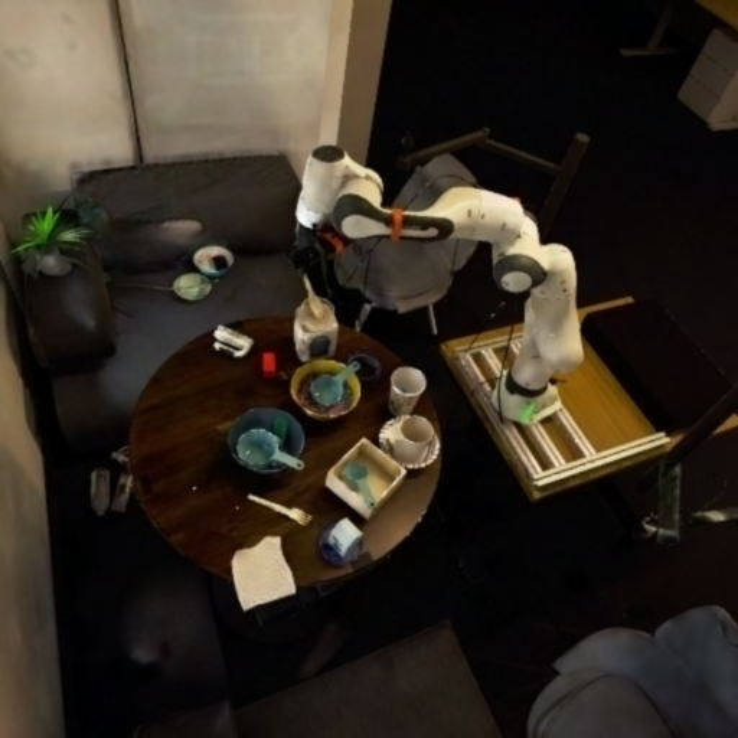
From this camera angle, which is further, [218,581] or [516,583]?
[516,583]

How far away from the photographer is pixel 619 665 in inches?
76.26

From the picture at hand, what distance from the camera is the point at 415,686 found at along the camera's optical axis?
6.226ft

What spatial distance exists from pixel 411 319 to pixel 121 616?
196.1 centimetres

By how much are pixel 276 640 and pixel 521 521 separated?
44.79 inches

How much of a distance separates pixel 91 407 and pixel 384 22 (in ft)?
6.406

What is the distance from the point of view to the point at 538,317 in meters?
1.596

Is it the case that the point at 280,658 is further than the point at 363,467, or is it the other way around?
the point at 280,658

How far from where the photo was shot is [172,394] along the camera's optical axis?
156.2 cm

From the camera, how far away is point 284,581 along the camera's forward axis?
131.4 centimetres

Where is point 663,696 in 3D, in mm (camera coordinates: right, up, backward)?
(899, -1000, -1897)

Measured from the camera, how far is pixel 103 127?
2.506 meters

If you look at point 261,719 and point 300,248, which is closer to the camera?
point 300,248

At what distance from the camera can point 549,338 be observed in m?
1.605

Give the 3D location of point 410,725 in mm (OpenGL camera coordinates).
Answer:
(121, -1049, -1830)

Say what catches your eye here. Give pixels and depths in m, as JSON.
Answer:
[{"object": "clear jar", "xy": [325, 330], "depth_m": 1.607}, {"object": "paper cup", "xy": [408, 381], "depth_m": 1.603}, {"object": "wooden box", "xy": [391, 477], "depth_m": 1.502}, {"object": "flat off-white sheet", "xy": [263, 561], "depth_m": 1.329}, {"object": "green plant", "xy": [43, 252], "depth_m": 2.223}, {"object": "teal measuring spoon", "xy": [356, 473], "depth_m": 1.487}]

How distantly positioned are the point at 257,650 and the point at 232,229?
1.753 meters

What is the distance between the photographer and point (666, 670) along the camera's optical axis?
190.6 cm
